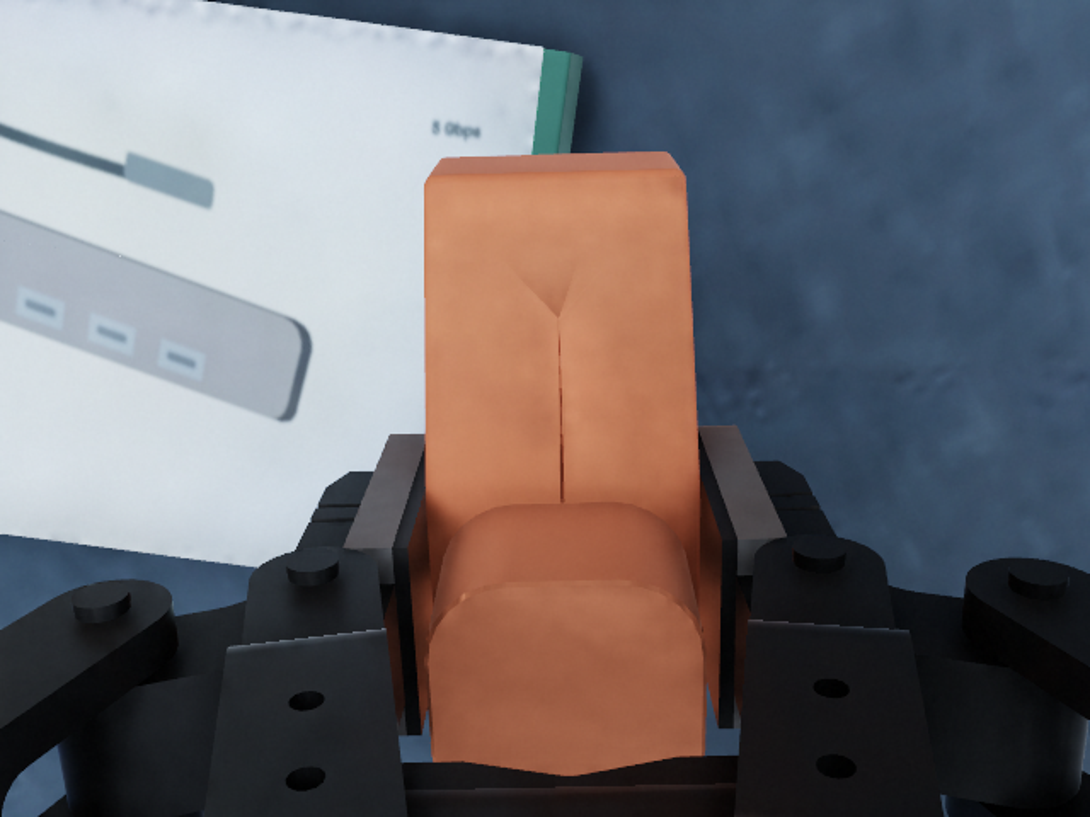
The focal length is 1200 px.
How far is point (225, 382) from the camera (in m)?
0.242
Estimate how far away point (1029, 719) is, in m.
0.104
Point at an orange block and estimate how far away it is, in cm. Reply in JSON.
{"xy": [547, 468], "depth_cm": 13.5}
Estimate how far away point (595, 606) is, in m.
0.117
